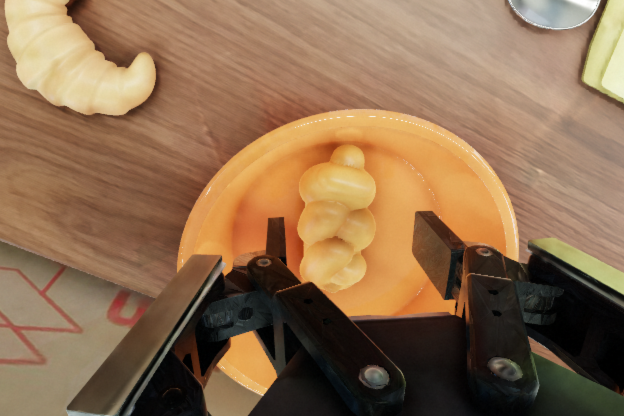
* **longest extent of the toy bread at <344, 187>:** 8 centimeters.
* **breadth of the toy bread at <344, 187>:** 4 centimeters.
